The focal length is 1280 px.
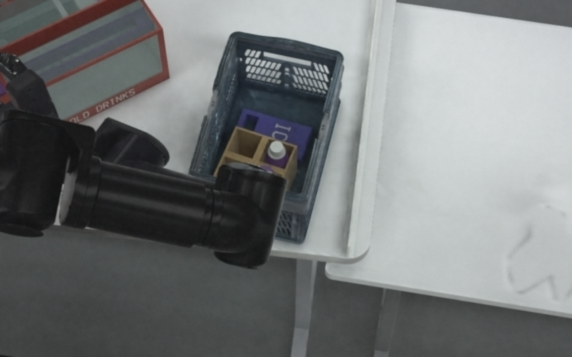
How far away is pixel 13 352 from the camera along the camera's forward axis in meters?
2.899

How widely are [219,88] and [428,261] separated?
472 mm

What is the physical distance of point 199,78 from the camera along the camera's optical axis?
235.6 cm

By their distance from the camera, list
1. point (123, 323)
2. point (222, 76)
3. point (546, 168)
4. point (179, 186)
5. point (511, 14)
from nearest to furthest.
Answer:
point (179, 186) → point (222, 76) → point (546, 168) → point (123, 323) → point (511, 14)

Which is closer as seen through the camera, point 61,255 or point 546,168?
point 546,168

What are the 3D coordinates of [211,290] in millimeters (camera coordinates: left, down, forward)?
(171, 259, 2975)

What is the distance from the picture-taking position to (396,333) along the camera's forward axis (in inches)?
115.32

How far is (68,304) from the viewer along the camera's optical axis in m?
2.954

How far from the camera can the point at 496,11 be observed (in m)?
3.350

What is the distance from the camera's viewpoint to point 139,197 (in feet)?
5.148

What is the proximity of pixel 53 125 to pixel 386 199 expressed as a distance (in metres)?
0.873

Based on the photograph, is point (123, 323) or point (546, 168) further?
point (123, 323)

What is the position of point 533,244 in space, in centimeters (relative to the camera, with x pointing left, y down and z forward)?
(-43.4, 11.5, 225.1)

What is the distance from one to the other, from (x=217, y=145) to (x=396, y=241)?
1.175 ft

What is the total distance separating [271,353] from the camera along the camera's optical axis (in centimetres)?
290.4

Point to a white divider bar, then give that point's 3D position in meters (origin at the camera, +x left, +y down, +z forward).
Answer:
(373, 15), at (-0.165, -0.308, 2.422)

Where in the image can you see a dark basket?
(295,219)

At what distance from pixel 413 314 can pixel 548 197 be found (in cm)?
73.6

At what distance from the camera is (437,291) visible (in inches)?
86.93
